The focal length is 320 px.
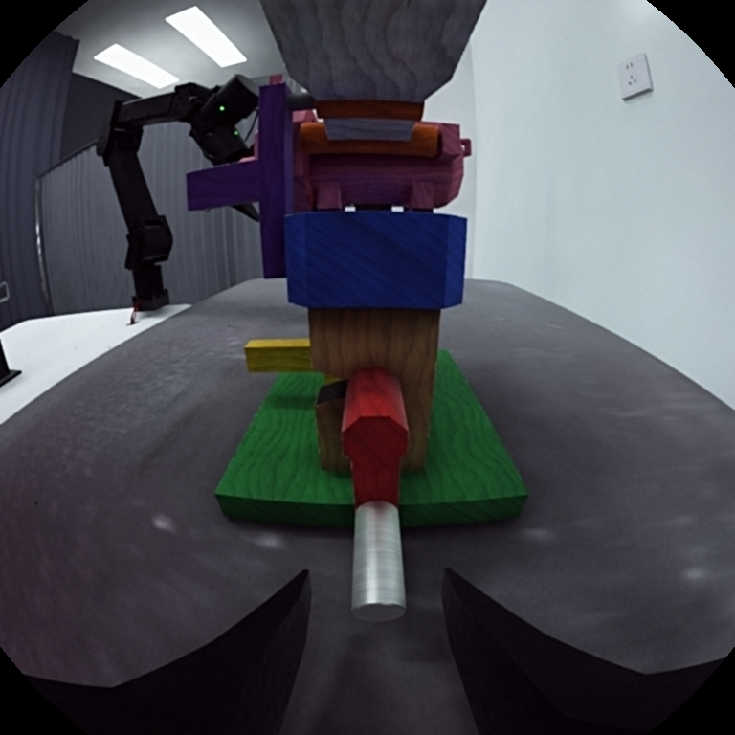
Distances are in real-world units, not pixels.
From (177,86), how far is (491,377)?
59.9 cm

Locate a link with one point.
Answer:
[257,181]

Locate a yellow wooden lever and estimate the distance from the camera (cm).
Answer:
(270,353), 17.1 cm

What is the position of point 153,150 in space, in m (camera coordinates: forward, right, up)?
(0.902, -0.900, 0.912)

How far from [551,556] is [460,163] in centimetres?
17.4

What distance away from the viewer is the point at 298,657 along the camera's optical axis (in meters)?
0.053

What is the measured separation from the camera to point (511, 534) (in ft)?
0.368

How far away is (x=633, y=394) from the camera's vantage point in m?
0.217

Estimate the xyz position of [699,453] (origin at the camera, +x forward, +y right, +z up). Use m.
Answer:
(0.133, 0.239, -0.062)

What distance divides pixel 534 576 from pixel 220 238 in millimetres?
1299

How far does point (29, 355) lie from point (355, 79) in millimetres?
610

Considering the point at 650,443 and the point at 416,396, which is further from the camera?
the point at 650,443

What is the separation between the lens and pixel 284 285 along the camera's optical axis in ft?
2.243

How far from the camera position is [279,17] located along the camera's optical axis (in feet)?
0.115

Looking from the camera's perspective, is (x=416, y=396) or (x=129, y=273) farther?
(x=129, y=273)

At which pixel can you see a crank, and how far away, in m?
(384, 589), 0.065 m

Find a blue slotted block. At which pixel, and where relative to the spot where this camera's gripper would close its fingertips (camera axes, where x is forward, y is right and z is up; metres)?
(395, 264), offset (0.012, 0.005, 0.091)

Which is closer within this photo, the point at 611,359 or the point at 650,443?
the point at 650,443

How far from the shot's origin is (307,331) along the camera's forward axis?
364mm

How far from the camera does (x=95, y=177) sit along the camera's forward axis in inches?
36.29

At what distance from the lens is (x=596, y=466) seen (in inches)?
5.64
